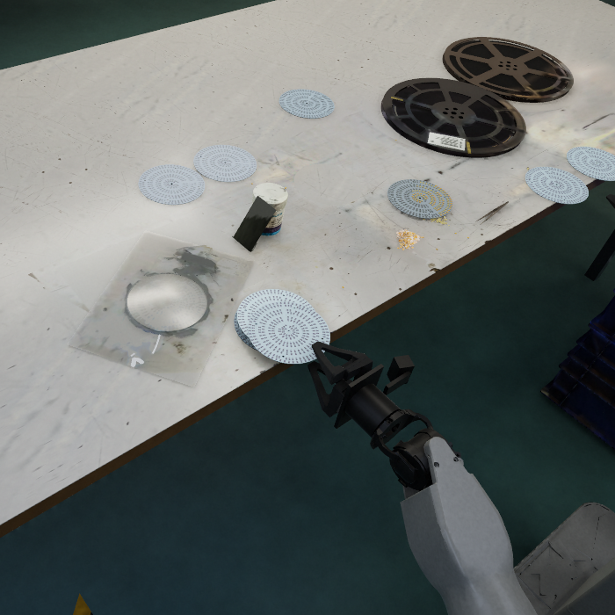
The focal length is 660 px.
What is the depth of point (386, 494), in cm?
175.9
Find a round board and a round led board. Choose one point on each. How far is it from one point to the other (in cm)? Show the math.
Round board: pixel (151, 188), depth ≈ 125.2 cm
Round led board: pixel (414, 205), depth ≈ 127.5 cm
Difference across the image ≈ 50.9 cm
Depth difference = 127.5 − 125.2 = 2.3 cm
Distance = √(difference across the image² + depth difference²) = √(50.9² + 2.3²) = 51.0 cm
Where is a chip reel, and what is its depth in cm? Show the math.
Position in the image: (524, 67)
Edges: (448, 46), (568, 91)
Size in the image = √((568 − 448)² + (91 − 46)²) = 128 px
True size ≈ 32.5 cm
Distance from the camera = focal length × true size ÷ size in the image = 660 × 32.5 ÷ 128 = 167.6 cm
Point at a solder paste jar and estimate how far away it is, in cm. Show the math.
Position in the image: (271, 191)
Edges: (253, 188), (287, 201)
Size in the image = √((287 − 253)² + (201 − 188)²) = 36 px
True size ≈ 6.3 cm
Distance from the camera = focal length × true size ÷ size in the image = 660 × 6.3 ÷ 36 = 115.5 cm
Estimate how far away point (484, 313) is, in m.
2.245
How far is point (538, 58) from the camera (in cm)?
173.5
